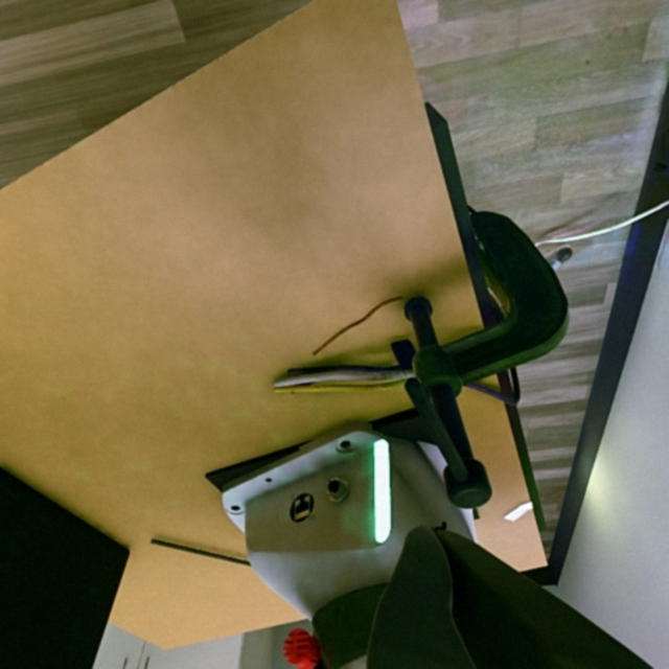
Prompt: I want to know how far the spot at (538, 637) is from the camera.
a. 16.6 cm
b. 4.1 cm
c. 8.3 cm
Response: c.

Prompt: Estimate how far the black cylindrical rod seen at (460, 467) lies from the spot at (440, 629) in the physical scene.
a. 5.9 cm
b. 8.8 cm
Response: b.

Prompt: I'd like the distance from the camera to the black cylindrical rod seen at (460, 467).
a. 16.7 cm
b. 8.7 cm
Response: a.

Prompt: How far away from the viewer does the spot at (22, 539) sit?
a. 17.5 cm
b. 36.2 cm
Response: b.

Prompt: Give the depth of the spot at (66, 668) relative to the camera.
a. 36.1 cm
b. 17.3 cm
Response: a.

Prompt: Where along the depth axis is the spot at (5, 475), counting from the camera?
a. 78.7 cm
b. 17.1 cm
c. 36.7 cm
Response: c.

